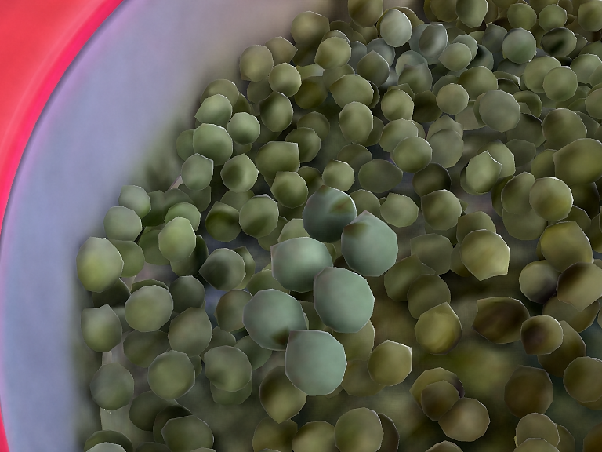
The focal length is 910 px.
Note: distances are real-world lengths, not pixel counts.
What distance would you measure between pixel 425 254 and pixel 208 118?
0.092 metres

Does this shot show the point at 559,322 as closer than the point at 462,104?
Yes

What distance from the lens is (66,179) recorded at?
243 millimetres

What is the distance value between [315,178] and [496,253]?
0.081 meters

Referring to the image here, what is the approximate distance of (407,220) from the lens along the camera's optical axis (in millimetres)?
247

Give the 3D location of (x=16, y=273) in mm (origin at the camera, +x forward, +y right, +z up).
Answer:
(210, -66, -11)

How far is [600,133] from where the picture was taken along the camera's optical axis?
0.813 ft

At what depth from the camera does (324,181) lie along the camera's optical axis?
0.269m

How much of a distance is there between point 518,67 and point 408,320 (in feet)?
0.386

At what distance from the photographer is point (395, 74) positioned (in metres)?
0.309

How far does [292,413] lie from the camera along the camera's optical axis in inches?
8.50

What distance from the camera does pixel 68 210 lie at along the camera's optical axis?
0.243 meters

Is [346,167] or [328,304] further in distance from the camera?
[346,167]

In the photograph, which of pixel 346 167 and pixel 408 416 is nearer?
pixel 408 416

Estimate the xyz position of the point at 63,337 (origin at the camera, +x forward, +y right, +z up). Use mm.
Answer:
(231, -60, -28)

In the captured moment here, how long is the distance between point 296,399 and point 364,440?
0.022m

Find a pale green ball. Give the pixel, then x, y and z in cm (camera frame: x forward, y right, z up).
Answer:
(304,259), at (21.2, 0.1, -0.8)

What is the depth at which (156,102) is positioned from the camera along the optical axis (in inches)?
11.03
